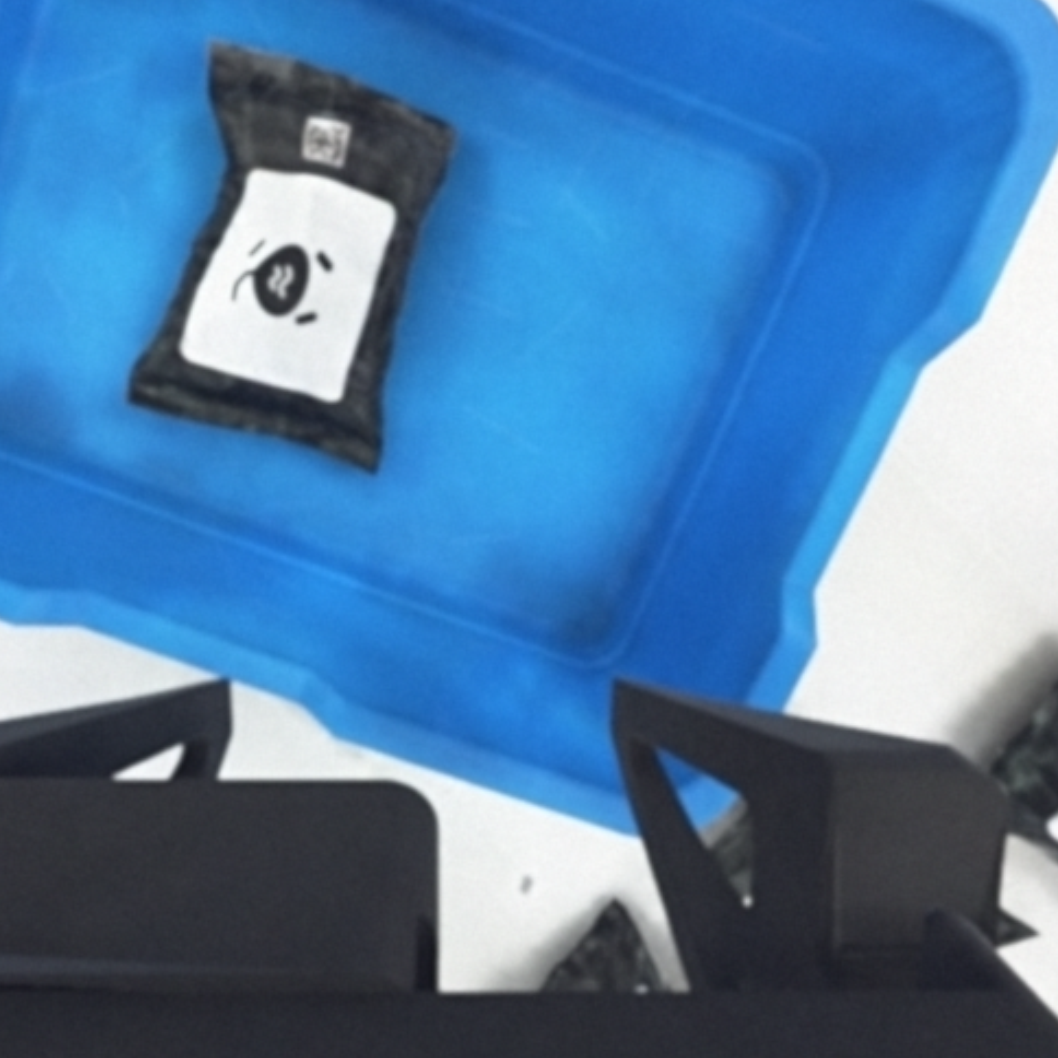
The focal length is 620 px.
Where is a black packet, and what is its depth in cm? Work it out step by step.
Location: (269, 252)
Edge pixels: (250, 432), (337, 72)
Size in pixels = √((337 - 250)² + (432 - 72)²) = 370 px
Real size ≈ 12.0 cm
Distance from the camera = focal length · real size / size in pixels = 620 · 12.0 / 370 = 20.1 cm
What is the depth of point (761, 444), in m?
0.198
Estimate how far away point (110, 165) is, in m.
0.220
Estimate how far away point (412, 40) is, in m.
0.214
